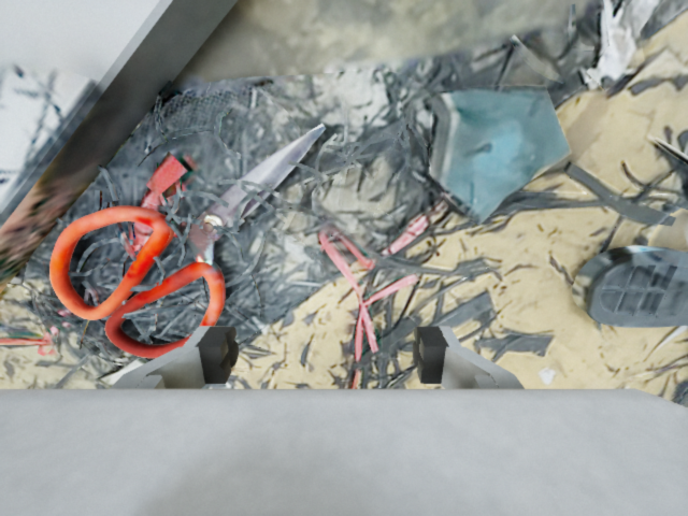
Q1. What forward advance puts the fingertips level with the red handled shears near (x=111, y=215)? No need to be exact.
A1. 9 centimeters

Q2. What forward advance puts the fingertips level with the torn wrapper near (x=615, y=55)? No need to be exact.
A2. 13 centimeters

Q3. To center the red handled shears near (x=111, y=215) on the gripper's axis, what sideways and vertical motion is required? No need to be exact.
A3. left: 15 centimeters, up: 4 centimeters

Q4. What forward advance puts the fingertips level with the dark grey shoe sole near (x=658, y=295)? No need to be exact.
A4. 12 centimeters

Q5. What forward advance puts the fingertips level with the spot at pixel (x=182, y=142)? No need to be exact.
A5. 11 centimeters

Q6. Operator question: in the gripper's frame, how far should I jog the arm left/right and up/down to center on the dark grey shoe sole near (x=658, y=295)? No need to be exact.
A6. right: 27 centimeters, down: 4 centimeters

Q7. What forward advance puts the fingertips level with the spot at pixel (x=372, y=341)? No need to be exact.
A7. 11 centimeters

